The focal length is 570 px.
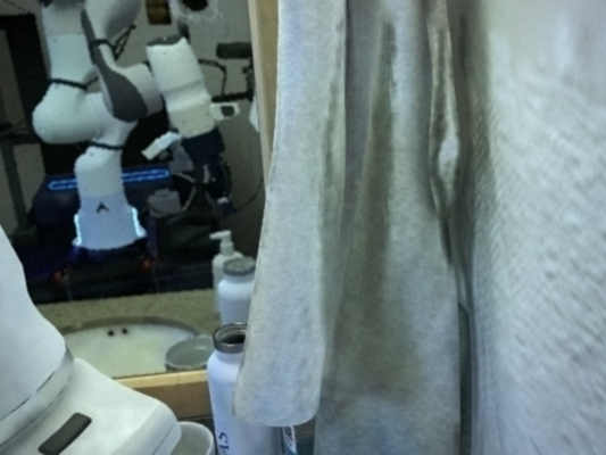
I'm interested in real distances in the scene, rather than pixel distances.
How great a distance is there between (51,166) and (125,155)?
0.282 feet

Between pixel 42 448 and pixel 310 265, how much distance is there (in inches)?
5.35

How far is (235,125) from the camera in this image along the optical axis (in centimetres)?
68.6

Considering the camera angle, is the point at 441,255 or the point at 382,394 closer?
the point at 441,255

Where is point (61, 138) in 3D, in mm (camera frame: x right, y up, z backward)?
(-278, 103, -676)

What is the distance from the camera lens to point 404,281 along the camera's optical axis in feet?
0.960

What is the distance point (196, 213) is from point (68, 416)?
48.6 cm

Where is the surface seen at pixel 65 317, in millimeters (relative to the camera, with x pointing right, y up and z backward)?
(-305, -116, -753)

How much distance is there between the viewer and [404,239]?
28.7cm

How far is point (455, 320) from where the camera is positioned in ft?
0.958

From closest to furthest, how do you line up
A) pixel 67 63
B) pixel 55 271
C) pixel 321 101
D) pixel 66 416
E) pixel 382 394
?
pixel 66 416, pixel 321 101, pixel 382 394, pixel 67 63, pixel 55 271

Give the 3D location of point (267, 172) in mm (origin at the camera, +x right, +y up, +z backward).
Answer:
(-42, 67, -696)

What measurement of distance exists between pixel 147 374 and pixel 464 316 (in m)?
0.599

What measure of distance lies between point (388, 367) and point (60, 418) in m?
0.161

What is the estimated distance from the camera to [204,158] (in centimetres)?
69.7

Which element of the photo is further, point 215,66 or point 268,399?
point 215,66

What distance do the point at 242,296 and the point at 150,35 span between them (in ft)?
1.105

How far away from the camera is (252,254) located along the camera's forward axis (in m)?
0.743

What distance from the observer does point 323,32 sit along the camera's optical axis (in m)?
0.268

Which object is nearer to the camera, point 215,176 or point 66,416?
point 66,416

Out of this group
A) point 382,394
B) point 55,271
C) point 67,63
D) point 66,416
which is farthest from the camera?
point 55,271

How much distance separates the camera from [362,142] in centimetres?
32.6

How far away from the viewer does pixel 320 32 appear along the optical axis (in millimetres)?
267
